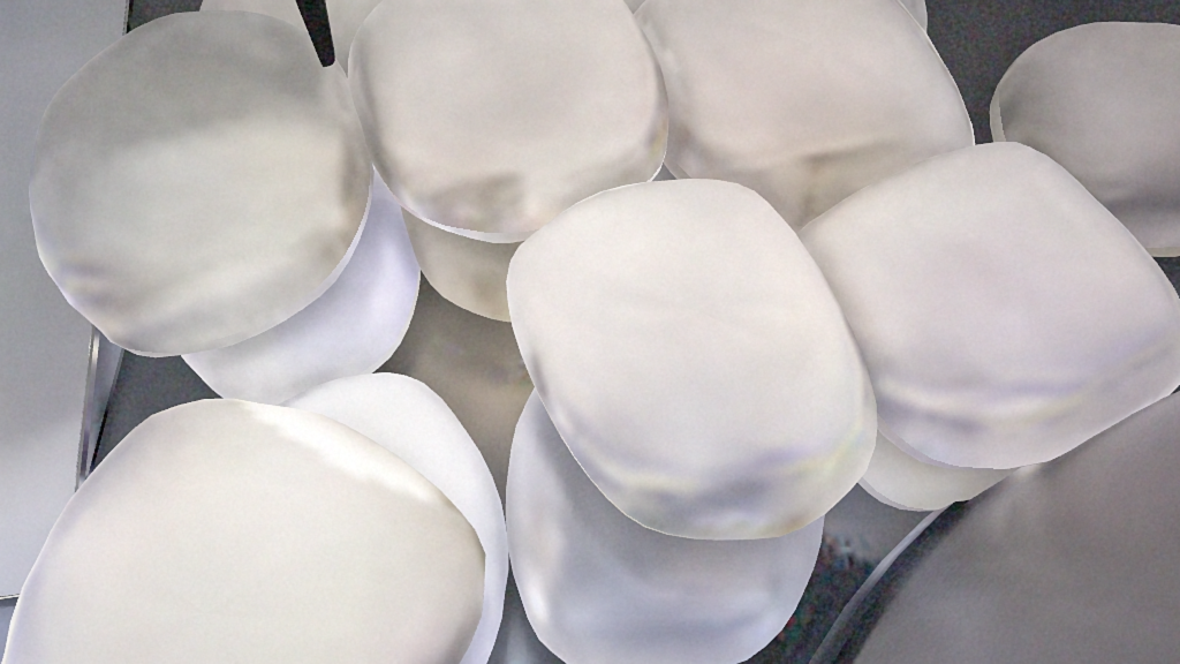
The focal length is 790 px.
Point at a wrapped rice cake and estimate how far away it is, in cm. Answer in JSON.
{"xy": [753, 376], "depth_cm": 17.9}
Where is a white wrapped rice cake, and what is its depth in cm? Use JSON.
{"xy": [207, 211], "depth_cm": 19.2}
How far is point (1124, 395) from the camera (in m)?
0.191
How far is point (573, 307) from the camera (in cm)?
18.7
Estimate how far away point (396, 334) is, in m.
0.248
